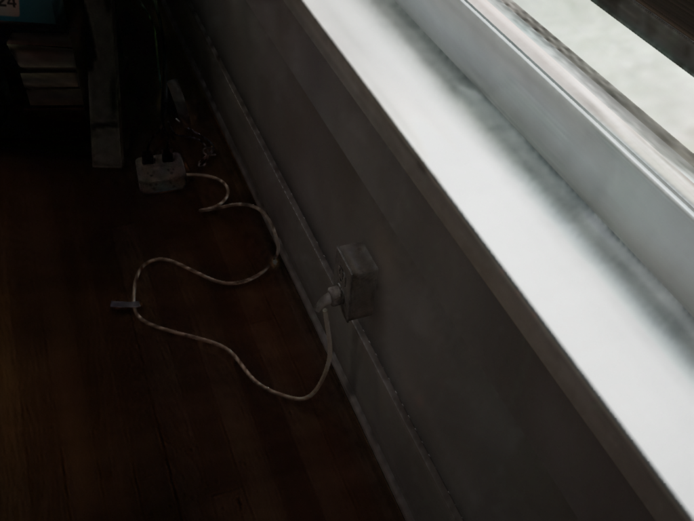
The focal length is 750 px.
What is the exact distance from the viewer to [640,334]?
17.53 inches

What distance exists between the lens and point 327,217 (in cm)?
130.9

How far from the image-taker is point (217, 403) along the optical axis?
4.351 feet

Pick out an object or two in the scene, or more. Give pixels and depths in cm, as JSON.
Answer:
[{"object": "wall socket", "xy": [362, 274], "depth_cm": 111.2}, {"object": "plug", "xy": [333, 299], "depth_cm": 115.6}]

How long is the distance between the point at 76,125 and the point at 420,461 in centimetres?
115.9

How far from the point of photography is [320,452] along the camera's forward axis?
1270 millimetres

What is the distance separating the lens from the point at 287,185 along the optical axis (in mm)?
1508

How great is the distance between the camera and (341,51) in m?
0.67

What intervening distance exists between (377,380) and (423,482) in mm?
178

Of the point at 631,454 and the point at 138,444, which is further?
the point at 138,444

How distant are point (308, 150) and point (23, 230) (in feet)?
2.26

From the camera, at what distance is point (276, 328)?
4.783ft

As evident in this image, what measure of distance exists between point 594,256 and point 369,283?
0.66 m

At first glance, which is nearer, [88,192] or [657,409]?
[657,409]

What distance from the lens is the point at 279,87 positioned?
1415 millimetres

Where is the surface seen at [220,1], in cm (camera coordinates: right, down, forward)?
(-28.7, -58.9, 171.6)

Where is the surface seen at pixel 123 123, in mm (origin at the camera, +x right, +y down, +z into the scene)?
(-564, -347, 1907)

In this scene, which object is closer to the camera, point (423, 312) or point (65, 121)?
point (423, 312)
